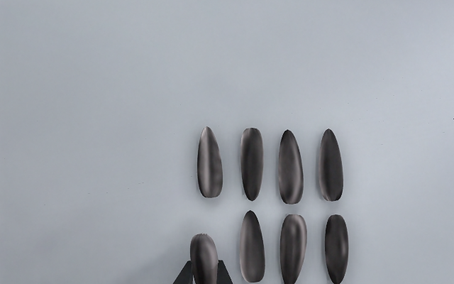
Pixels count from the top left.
**Question:** How far is the sunflower seed located at (250, 258) in front of your fingers, counting only the direction they point (metres)?
**Answer:** 0.015m.

**Question:** What lateral correction lines the TCP up with the sunflower seed located at (250, 258) (metres)?
**Answer:** Right by 0.017m.

